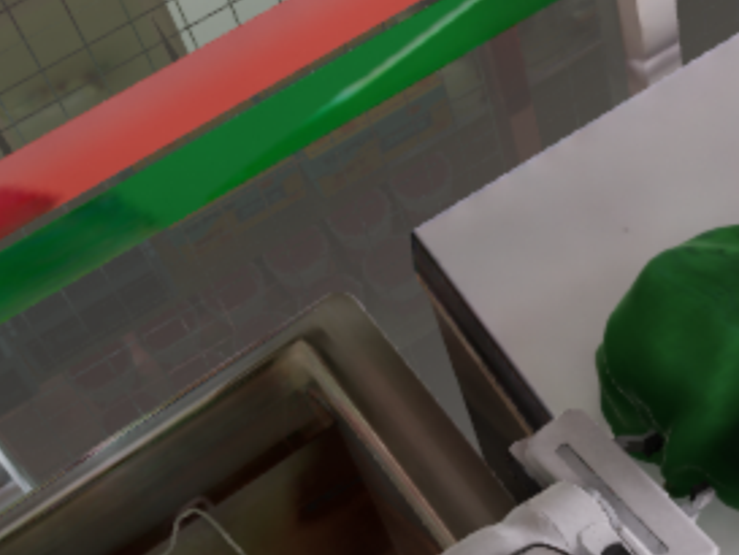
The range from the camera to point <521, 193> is 2.12 m.
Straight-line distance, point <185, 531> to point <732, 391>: 0.70 m.
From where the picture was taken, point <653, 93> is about 2.15 m away.
